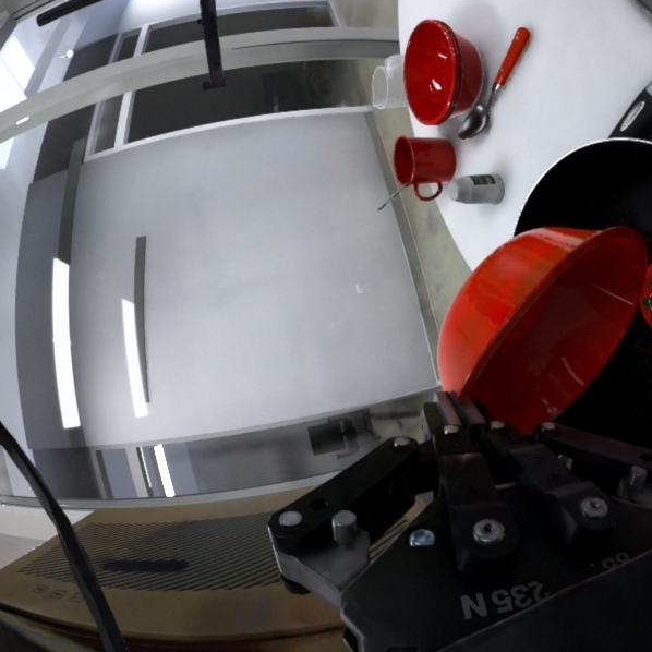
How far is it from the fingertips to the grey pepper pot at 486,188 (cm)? 35.2
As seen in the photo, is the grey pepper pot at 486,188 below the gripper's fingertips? no
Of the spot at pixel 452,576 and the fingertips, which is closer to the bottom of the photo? the spot at pixel 452,576
